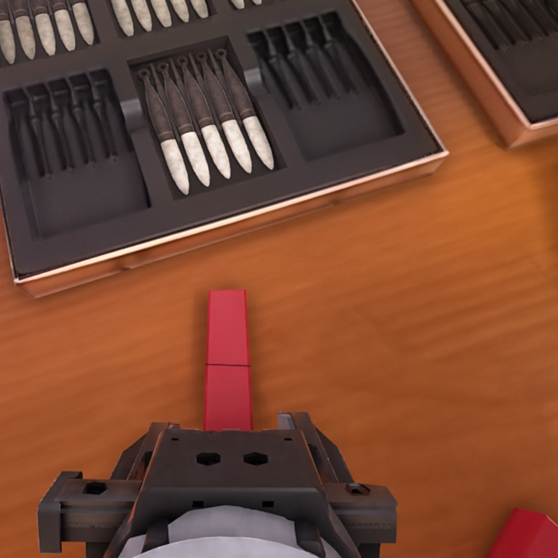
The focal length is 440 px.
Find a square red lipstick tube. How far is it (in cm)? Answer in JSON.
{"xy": [227, 341], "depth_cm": 19.2}
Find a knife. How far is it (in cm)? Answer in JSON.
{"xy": [193, 93], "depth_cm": 24.5}
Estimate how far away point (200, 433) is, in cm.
10.3
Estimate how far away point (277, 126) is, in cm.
23.2
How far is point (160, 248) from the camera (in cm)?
21.5
